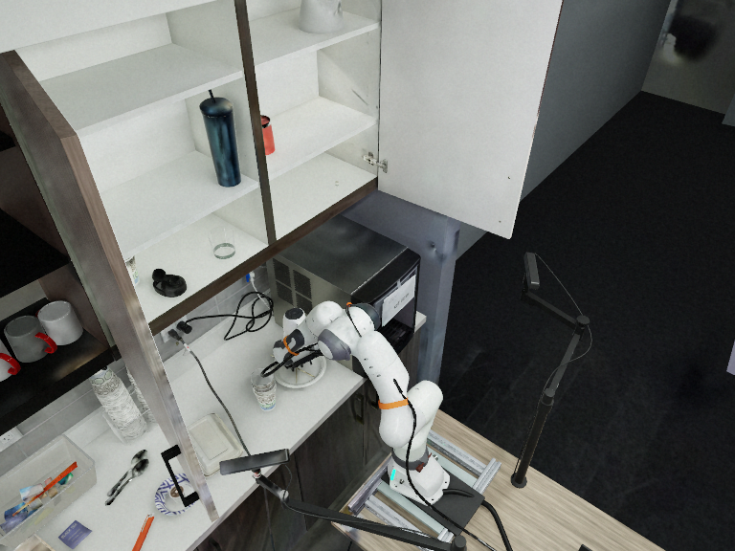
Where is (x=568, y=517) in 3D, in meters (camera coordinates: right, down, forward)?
(0.696, 0.834, 1.856)

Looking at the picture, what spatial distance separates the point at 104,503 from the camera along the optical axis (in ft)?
6.373

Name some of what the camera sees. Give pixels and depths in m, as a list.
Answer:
- mug [30,338]: 1.514 m
- cabinet door [462,69]: 1.791 m
- white paper [407,289]: 2.213 m

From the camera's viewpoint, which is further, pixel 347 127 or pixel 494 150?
pixel 347 127

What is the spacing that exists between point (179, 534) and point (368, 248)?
1.211m

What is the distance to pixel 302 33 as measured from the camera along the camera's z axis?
1.769 meters

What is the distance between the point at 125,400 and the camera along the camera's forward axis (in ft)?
6.575

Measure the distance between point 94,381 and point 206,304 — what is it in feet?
1.764

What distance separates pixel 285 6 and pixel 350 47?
0.846 feet

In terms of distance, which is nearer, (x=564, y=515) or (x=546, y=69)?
(x=546, y=69)

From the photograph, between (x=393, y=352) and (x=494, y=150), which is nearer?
(x=393, y=352)

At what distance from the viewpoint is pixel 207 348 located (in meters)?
2.405

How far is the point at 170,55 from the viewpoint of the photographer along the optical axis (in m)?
1.599

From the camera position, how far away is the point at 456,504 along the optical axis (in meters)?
1.854

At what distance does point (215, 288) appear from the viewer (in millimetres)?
1818

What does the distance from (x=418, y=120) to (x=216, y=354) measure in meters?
1.303

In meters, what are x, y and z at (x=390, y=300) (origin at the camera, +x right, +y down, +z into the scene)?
(0.093, 0.097, 2.129)

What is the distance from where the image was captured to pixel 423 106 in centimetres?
195.7
